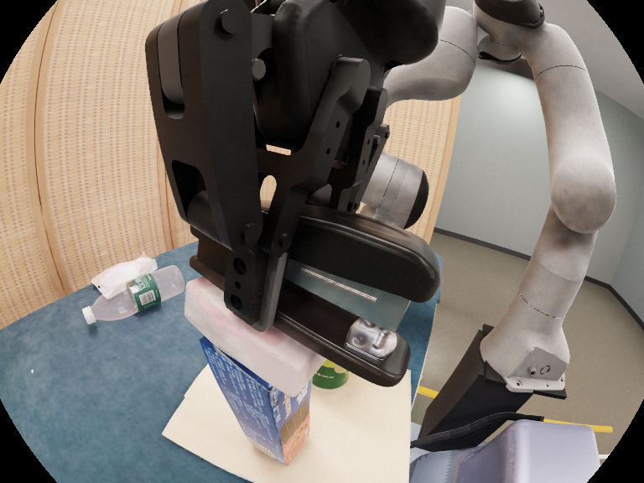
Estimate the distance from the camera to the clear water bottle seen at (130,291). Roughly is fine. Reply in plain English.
That's 14 in.
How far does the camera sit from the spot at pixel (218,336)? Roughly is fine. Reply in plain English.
About 4 in from the camera.
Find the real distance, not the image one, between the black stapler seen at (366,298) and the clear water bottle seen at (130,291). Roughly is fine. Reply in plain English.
approx 18 in
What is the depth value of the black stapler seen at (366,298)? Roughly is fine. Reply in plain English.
The black stapler seen at (366,298) sits about 3 in away.
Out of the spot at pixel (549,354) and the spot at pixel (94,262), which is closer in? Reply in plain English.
Looks like the spot at pixel (549,354).
